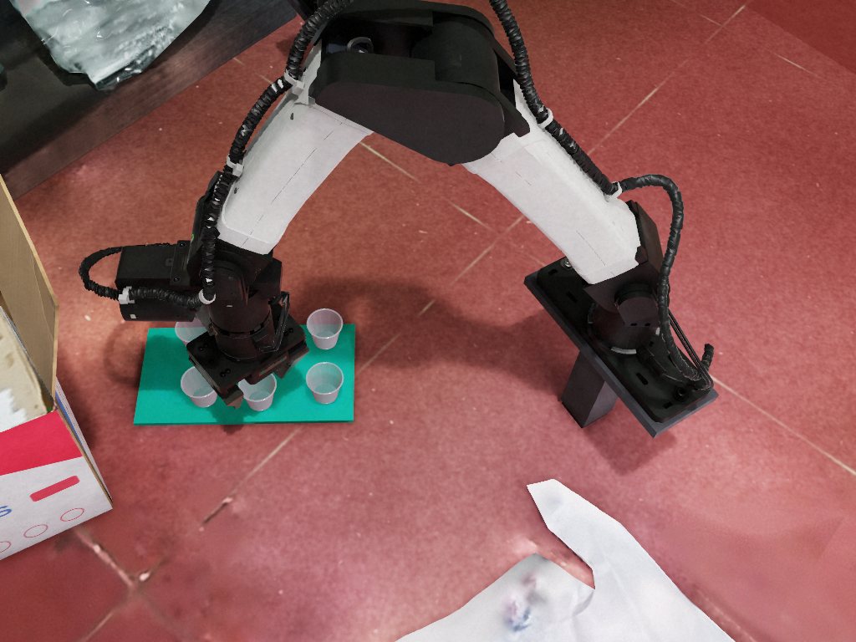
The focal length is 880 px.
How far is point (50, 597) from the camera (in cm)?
85.1
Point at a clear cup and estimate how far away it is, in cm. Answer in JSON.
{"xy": [327, 380], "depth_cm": 99.4}
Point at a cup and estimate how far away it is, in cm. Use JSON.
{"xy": [317, 323], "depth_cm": 102.2}
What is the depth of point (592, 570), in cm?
90.5
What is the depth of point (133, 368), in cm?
99.8
